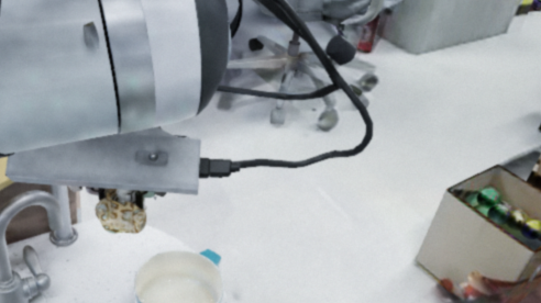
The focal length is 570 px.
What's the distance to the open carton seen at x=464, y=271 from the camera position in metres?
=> 1.63 m
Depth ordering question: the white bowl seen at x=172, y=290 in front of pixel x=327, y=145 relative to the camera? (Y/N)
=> Y
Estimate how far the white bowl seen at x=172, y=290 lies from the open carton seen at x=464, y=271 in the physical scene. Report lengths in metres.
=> 1.06 m
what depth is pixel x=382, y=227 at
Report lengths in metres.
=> 1.88 m
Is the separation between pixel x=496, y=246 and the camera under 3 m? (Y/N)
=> Y
